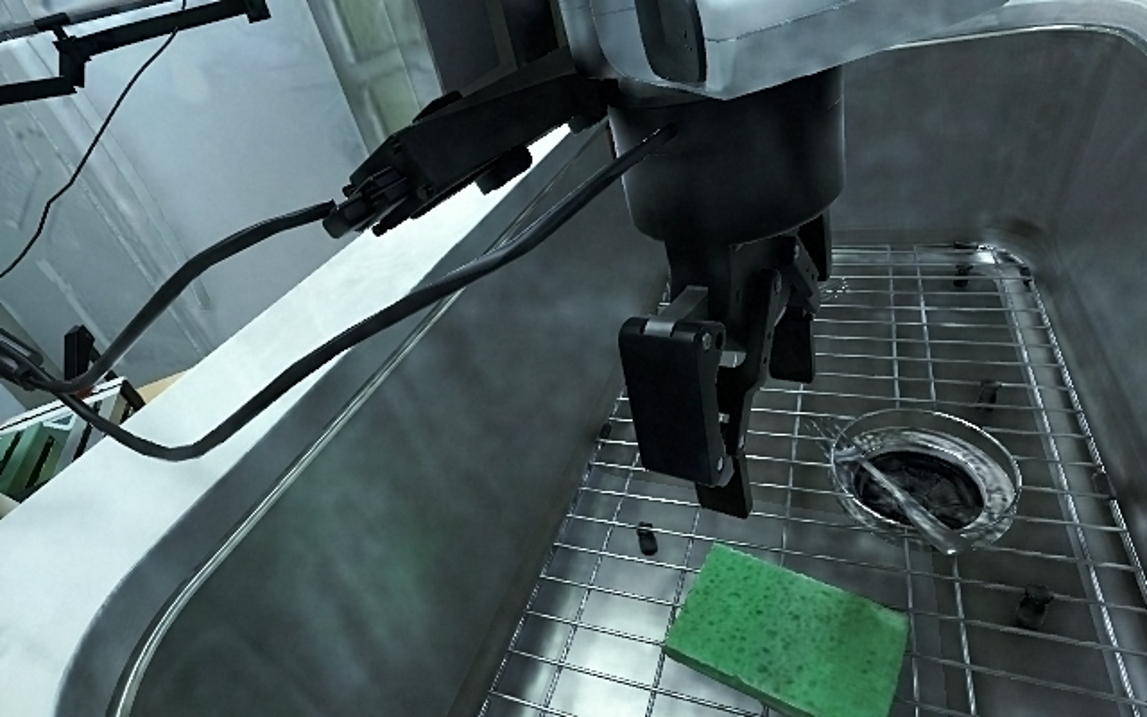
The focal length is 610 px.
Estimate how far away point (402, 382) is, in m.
0.324
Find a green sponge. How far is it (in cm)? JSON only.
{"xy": [839, 633], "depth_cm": 33.9}
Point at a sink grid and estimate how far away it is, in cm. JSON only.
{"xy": [1042, 599], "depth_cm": 34.7}
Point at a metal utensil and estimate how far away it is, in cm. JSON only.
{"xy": [929, 524], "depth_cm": 39.6}
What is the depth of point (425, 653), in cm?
33.8
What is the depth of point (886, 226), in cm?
68.5
